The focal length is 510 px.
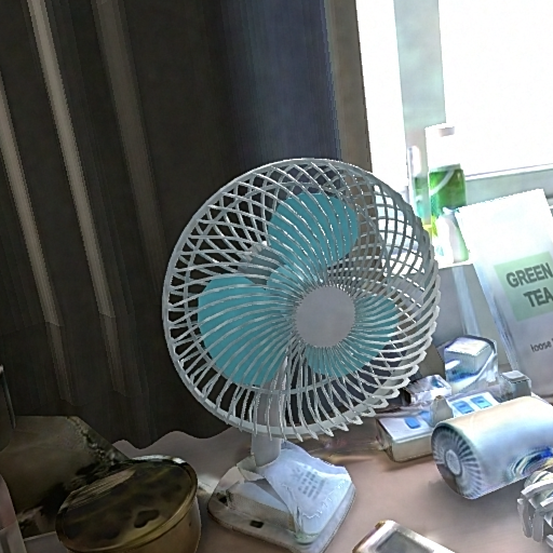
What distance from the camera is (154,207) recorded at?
596mm

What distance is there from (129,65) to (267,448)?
42.7cm

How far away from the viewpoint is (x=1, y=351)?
0.620 m

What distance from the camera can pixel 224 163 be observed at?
1.996 feet

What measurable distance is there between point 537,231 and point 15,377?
0.661m

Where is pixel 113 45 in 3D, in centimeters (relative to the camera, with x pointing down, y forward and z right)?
(-25.5, 55.9, -18.0)

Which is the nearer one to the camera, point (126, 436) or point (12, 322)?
point (12, 322)

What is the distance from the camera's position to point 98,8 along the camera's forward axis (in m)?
0.557

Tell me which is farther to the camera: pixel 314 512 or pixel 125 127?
pixel 125 127

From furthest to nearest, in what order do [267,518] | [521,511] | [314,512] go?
[267,518]
[314,512]
[521,511]

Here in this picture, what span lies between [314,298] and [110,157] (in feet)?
1.185

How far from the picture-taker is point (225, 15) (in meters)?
0.549

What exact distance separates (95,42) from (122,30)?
45 millimetres

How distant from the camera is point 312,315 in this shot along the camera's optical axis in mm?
358

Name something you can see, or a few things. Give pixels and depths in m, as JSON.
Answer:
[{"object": "fan", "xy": [282, 293], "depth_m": 0.394}, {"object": "round brownish-gold container", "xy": [108, 525], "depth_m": 0.444}]

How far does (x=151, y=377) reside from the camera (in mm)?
655

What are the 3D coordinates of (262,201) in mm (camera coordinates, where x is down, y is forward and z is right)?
(-62, 419, -11)

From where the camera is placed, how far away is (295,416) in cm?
65.2
